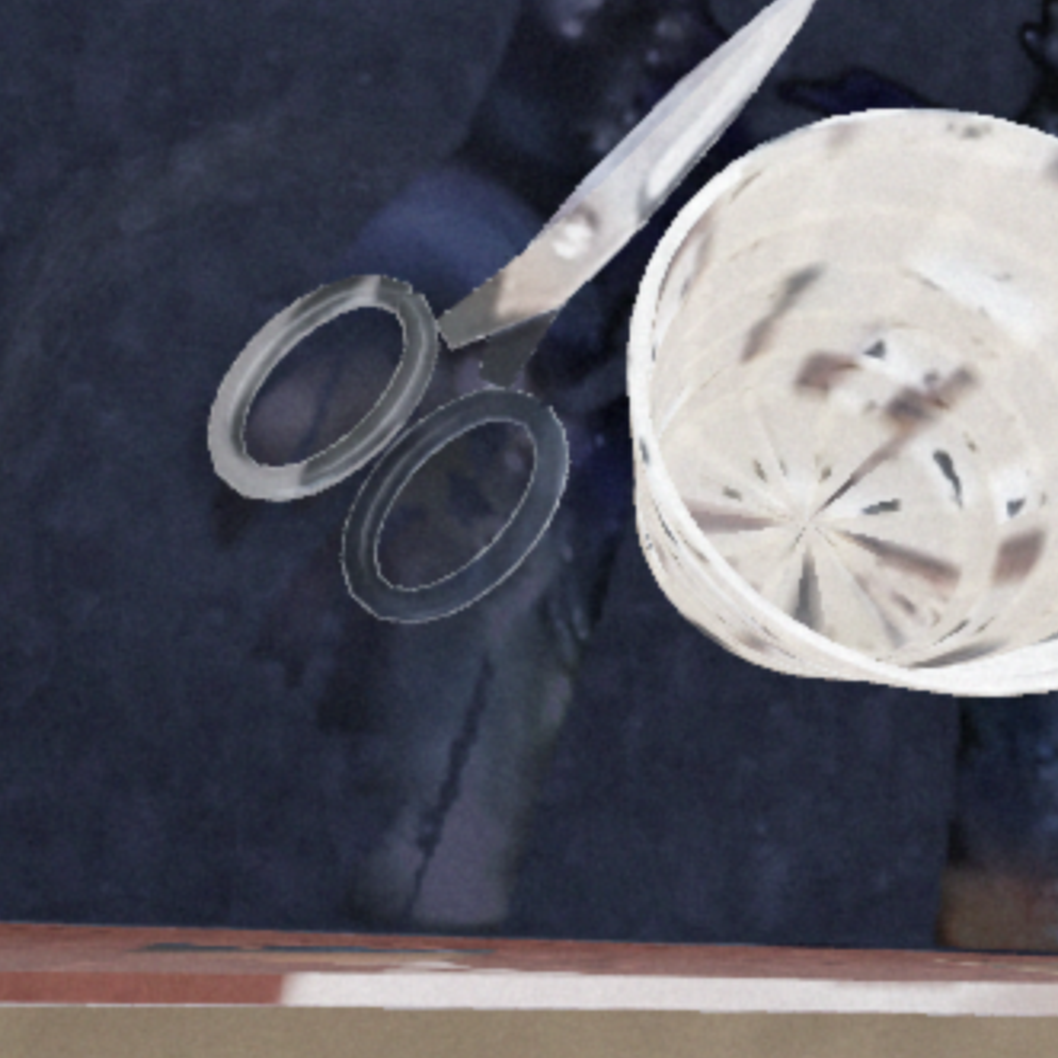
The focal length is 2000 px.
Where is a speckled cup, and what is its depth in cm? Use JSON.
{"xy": [851, 397], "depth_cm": 44.6}
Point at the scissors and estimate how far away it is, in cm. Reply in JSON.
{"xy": [647, 183], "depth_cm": 39.6}
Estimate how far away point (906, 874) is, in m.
0.429
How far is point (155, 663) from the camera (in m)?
0.388
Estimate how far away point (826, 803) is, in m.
0.428
